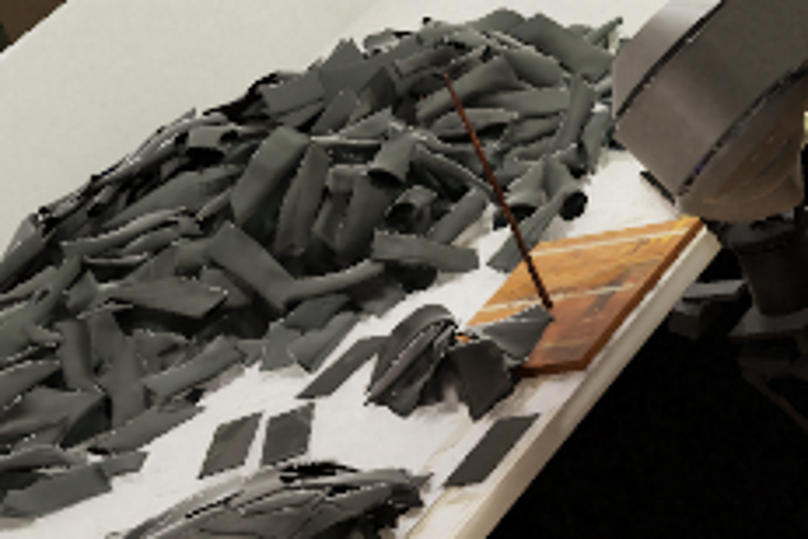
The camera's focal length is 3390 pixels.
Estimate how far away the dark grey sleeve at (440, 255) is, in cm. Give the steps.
Physical span ≈ 10.3 cm
Endpoints: (374, 245), (478, 261)
Apparent span = √((478 - 374)² + (261 - 245)²) = 105 px
Distance = focal length × physical span / apparent span = 3390 × 10.3 / 105 = 332.5 cm
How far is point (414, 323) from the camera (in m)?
3.063
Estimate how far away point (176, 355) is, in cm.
329.2
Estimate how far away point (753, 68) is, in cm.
203.4
